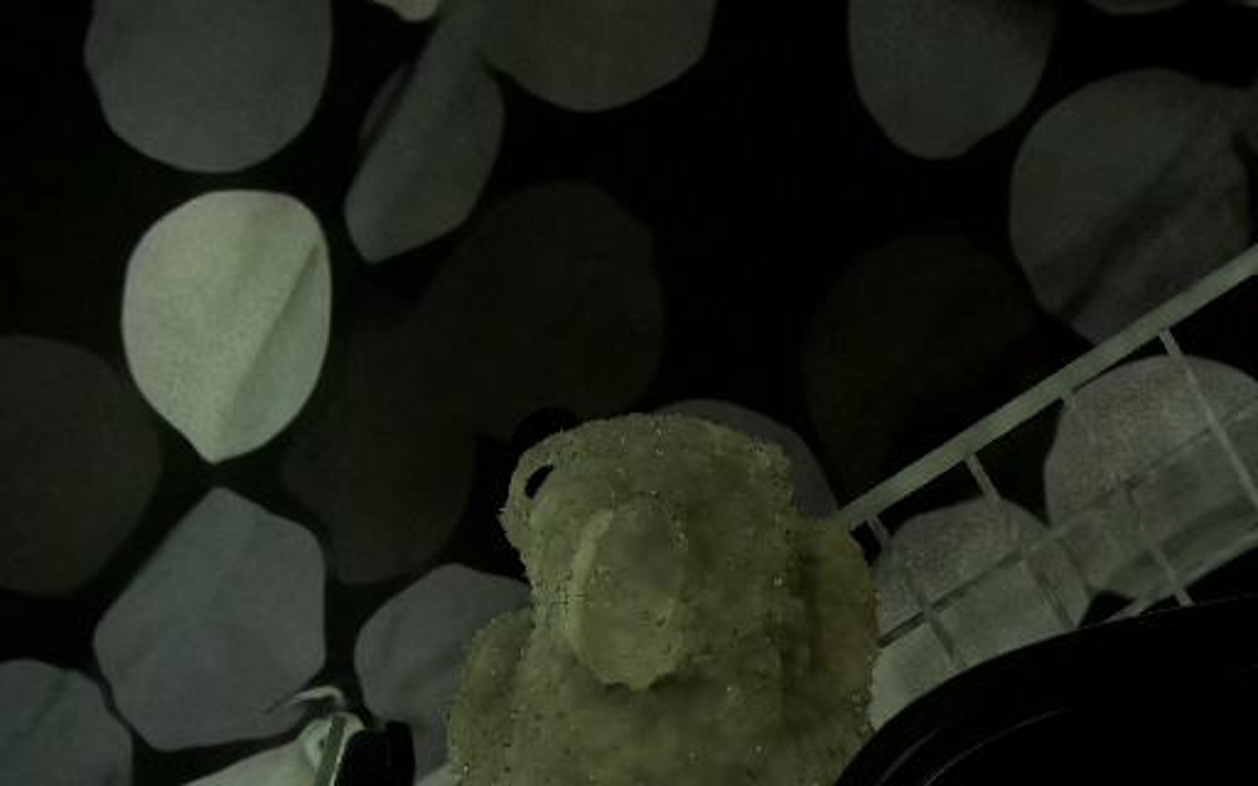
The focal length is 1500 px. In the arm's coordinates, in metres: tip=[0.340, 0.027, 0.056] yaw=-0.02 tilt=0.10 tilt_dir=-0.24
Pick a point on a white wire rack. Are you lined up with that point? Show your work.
White wire rack: pixel (1035, 404)
Where the gripper would land: (659, 511)
Error right in the image ≈ 0.100 m
Error up in the image ≈ 0.008 m
Image right, in the arm's axes = (cos(yaw), sin(yaw)) = (cos(-0.02), sin(-0.02)) = (1.000, -0.020)
Image up, in the arm's axes = (-sin(yaw), cos(yaw)) = (0.020, 1.000)
Move = error right * image right + error up * image up = 0.100 * (1.000, -0.020) + 0.008 * (0.020, 1.000) = (0.100, 0.006) m
Goal = tip + move = (0.340, 0.027) + (0.100, 0.006) = (0.440, 0.033) m
Length of the move = sqrt(0.100^2 + 0.006^2) = 0.100 m
Lined up (within 0.02 m)? 0.100 >= 0.02, so no
